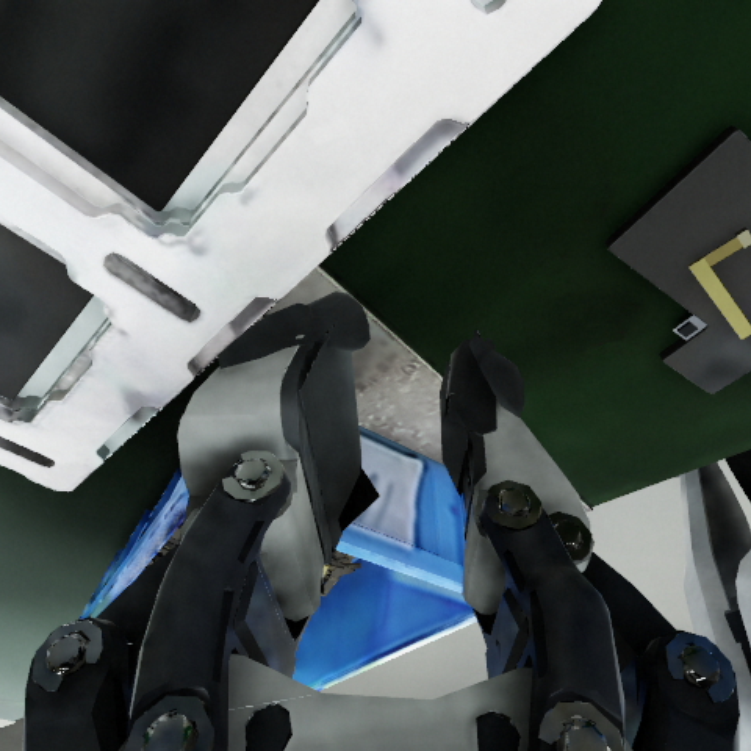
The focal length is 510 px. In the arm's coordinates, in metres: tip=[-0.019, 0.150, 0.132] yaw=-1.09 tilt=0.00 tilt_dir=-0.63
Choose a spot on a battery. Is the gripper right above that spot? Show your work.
Battery: pixel (726, 190)
Spot straight below the gripper: (409, 260)
Error right in the image ≈ 0.087 m
Error up in the image ≈ 0.026 m
Image right, in the arm's axes = (cos(yaw), sin(yaw)) = (cos(-1.09), sin(-1.09)) = (0.462, -0.887)
Image up, in the arm's axes = (-sin(yaw), cos(yaw)) = (0.887, 0.462)
Move = error right · image right + error up · image up = 0.087 · (0.462, -0.887) + 0.026 · (0.887, 0.462) = (0.063, -0.065) m
Target = tip + move = (-0.019, 0.150) + (0.063, -0.065) = (0.044, 0.085) m
Distance to move = √(0.063² + (-0.065)²) = 0.091 m
Lined up (within 0.02 m)? 0.091 ≥ 0.02, so no
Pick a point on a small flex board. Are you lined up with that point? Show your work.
Small flex board: pixel (743, 233)
Spot straight below the gripper: (409, 260)
Error right in the image ≈ 0.096 m
Error up in the image ≈ 0.013 m
Image right, in the arm's axes = (cos(yaw), sin(yaw)) = (cos(-1.09), sin(-1.09)) = (0.462, -0.887)
Image up, in the arm's axes = (-sin(yaw), cos(yaw)) = (0.887, 0.462)
Move = error right · image right + error up · image up = 0.096 · (0.462, -0.887) + 0.013 · (0.887, 0.462) = (0.056, -0.079) m
Target = tip + move = (-0.019, 0.150) + (0.056, -0.079) = (0.037, 0.071) m
Distance to move = √(0.056² + (-0.079)²) = 0.097 m
Lined up (within 0.02 m)? 0.097 ≥ 0.02, so no
